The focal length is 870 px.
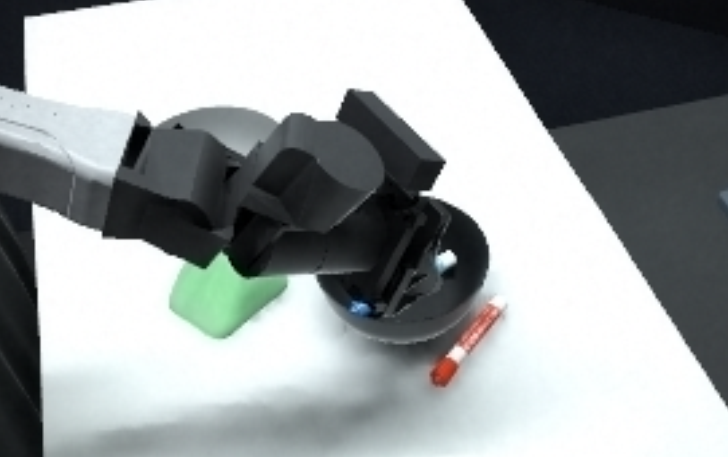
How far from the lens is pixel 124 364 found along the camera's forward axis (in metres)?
0.854

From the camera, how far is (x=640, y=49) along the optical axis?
2.473 metres

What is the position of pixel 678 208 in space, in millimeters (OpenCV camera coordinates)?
(751, -47, 2011)

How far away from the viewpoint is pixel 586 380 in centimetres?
81.2

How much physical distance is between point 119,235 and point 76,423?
30.9 centimetres

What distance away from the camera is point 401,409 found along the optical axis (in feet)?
2.627

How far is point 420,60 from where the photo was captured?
3.894 ft

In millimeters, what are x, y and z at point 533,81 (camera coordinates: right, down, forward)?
(473, -403, 2382)

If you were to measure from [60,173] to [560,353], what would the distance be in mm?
498

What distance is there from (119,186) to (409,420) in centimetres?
37.1

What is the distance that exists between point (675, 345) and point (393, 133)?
1.362 ft

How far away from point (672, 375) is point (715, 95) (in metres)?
1.720

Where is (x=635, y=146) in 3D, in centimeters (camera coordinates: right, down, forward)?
(69.7, -20.9, 217.3)

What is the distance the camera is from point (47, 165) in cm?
54.3

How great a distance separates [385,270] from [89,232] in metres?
0.454

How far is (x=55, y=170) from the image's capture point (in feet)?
1.786

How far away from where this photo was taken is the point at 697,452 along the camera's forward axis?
2.465 ft

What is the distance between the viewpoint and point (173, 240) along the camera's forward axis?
22.26 inches
